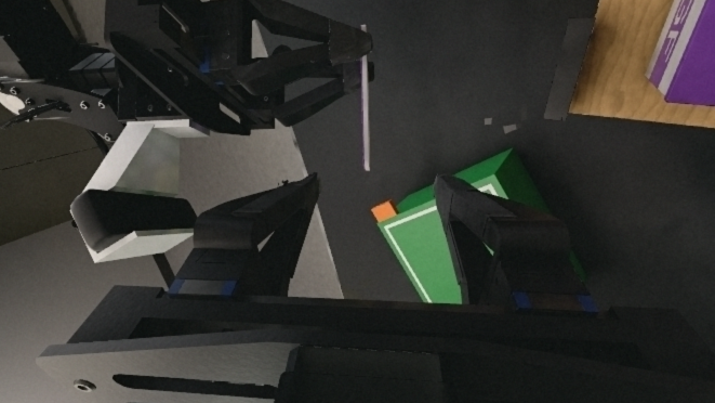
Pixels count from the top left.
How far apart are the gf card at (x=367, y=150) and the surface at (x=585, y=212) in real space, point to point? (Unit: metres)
About 0.287 metres

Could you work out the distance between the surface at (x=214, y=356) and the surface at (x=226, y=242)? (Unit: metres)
About 0.043 metres

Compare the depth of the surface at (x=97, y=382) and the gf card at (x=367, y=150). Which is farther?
The gf card at (x=367, y=150)

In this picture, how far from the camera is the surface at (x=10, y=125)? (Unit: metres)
About 0.185 metres

